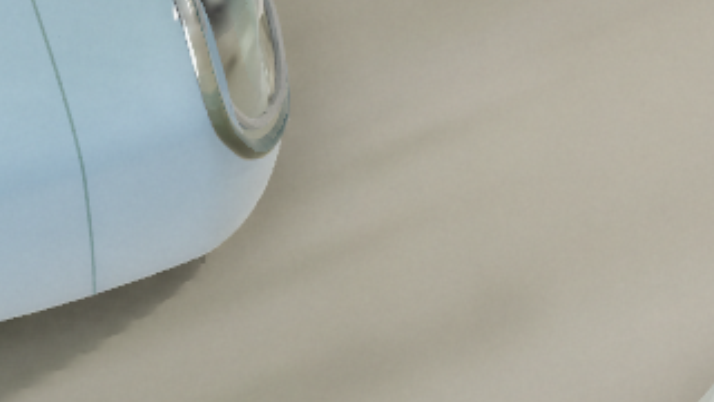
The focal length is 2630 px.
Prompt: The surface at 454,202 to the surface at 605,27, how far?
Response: 4.1 cm

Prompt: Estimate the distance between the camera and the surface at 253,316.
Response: 42.8 cm

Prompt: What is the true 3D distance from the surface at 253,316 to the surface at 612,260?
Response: 6.0 cm

